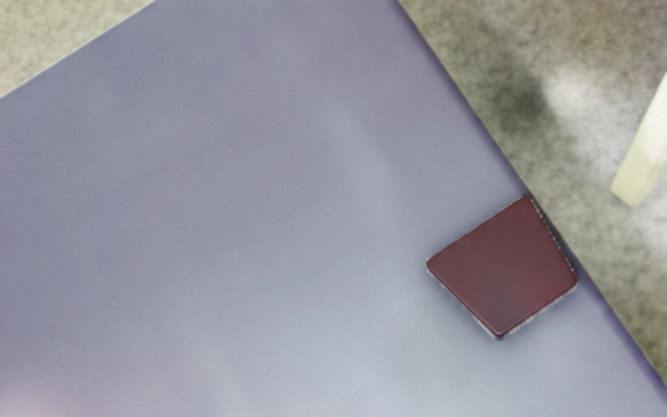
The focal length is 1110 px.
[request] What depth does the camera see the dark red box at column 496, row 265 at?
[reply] 70.6 cm.
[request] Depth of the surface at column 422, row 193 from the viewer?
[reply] 74.8 cm.
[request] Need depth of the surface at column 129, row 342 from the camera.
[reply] 75.6 cm.
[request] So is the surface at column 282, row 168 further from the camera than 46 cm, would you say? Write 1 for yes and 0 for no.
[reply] 1
